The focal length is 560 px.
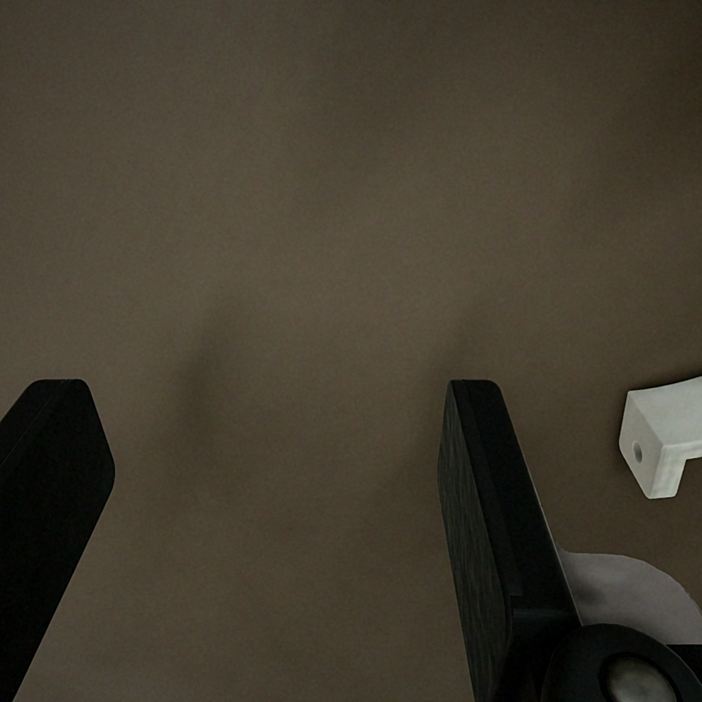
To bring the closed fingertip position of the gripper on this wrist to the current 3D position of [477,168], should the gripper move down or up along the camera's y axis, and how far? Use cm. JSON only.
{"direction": "up", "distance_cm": 4.7}

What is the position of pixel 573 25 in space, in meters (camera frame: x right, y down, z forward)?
(0.039, -0.057, 0.097)

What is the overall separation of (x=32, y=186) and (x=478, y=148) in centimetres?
9.0

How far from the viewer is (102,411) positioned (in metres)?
0.148

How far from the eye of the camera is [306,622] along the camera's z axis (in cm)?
20.8

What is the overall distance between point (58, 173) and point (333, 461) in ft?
0.324

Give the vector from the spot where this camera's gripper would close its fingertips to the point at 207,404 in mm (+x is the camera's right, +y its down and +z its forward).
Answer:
(-26, 4, 58)

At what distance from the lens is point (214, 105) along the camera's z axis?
105 millimetres

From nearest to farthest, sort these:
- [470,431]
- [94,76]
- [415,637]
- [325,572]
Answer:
[470,431]
[94,76]
[325,572]
[415,637]

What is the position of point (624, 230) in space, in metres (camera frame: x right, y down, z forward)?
(0.058, -0.026, 0.119)

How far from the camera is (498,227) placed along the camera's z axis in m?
0.119

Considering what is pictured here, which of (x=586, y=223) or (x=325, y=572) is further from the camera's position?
(x=325, y=572)

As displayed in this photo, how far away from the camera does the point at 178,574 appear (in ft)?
0.625

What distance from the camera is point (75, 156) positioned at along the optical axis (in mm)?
110

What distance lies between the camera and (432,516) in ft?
0.570

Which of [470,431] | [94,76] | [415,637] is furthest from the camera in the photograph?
[415,637]

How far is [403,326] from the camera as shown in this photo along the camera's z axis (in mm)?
133

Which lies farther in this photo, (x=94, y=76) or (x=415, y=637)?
(x=415, y=637)

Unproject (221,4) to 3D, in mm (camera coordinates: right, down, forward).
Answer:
(-22, -60, 95)

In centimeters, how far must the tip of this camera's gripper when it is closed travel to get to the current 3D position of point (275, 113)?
5.8

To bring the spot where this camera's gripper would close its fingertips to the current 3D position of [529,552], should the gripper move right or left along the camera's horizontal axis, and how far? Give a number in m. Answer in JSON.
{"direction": "right", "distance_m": 0.030}

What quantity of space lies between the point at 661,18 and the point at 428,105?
4.2 cm

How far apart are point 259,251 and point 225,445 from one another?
0.200 feet

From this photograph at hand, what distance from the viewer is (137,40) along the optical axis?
9.8 centimetres

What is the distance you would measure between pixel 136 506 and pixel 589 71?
0.163 metres

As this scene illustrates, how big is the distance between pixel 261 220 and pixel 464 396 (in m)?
0.065

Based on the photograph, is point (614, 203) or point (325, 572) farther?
point (325, 572)
